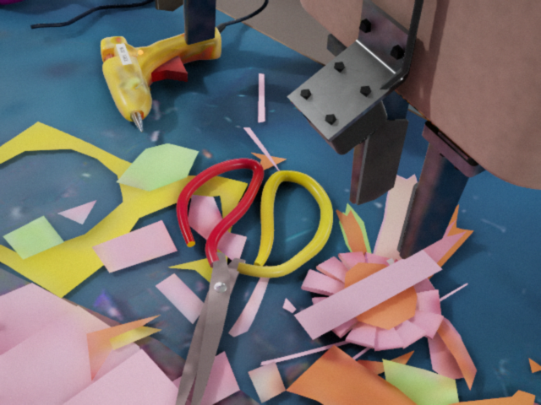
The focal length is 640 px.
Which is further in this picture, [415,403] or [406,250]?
[415,403]

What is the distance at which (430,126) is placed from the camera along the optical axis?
0.794 feet

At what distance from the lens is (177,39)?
56.1cm

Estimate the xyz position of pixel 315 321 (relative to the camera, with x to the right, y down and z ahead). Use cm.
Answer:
(2.7, 7.1, 38.2)

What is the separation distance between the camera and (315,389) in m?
0.355

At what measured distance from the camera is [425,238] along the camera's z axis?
12.11 inches

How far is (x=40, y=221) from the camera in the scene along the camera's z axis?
0.433 meters

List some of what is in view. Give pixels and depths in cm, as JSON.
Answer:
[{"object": "paper clipping", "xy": [264, 378], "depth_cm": 36.2}, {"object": "paper cutout", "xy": [33, 239], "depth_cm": 42.2}, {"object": "scissors", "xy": [205, 356], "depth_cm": 36.4}, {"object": "yellow glue gun", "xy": [117, 60], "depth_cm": 53.2}, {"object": "green paper scrap", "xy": [171, 157], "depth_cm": 48.4}, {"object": "pink paper strip", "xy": [413, 265], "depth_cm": 41.4}]

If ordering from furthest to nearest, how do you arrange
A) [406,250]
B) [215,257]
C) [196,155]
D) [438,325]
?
[196,155] > [215,257] > [438,325] > [406,250]

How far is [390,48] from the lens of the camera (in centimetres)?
22.6

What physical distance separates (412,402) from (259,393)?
8.5 centimetres

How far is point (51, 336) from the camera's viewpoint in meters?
0.374

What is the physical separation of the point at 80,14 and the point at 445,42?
1.580 feet

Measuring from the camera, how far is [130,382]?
1.162ft

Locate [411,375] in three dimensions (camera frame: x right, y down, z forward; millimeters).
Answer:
(81, 100, 370)

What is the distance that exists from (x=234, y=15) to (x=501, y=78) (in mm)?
1944

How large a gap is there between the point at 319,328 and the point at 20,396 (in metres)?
0.171

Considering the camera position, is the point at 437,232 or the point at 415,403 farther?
the point at 415,403
